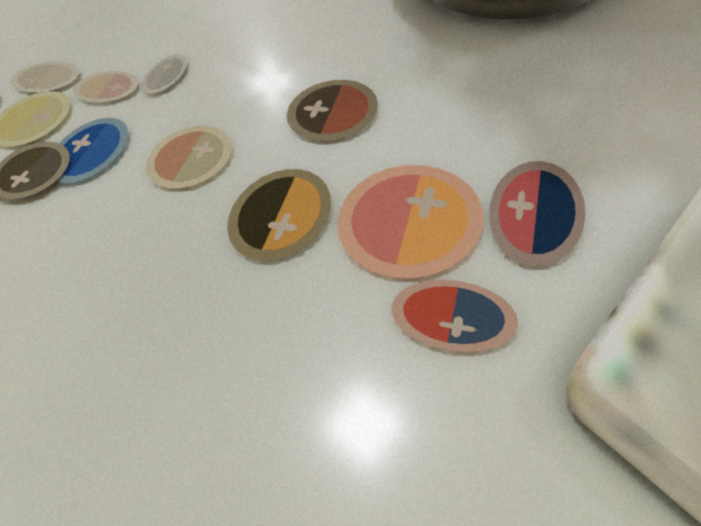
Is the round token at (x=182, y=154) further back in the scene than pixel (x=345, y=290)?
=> Yes.
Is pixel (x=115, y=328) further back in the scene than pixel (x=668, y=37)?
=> No.
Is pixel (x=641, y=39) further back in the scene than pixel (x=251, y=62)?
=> No.
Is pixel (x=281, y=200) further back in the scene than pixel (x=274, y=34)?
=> No.
